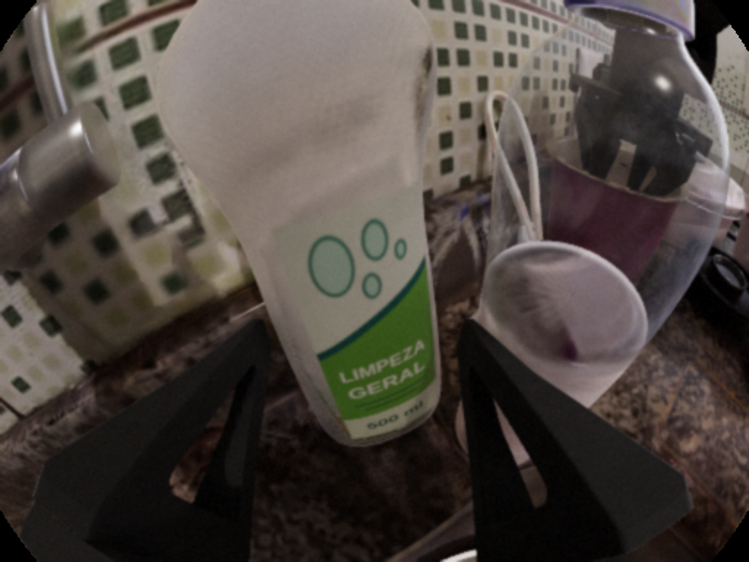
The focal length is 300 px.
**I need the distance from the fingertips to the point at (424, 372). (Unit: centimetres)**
4.5 centimeters

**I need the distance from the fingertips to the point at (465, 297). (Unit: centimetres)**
16.3 centimeters

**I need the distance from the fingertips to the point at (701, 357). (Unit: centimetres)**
28.7 centimeters

